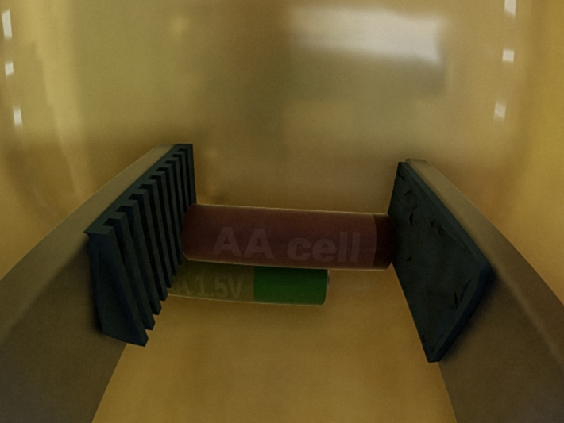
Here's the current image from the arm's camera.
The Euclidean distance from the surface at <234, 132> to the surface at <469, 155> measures 2.4 inches.
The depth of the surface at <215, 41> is 2.4 inches.
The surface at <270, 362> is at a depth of 2.8 inches.
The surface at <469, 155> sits 2.7 inches from the camera.
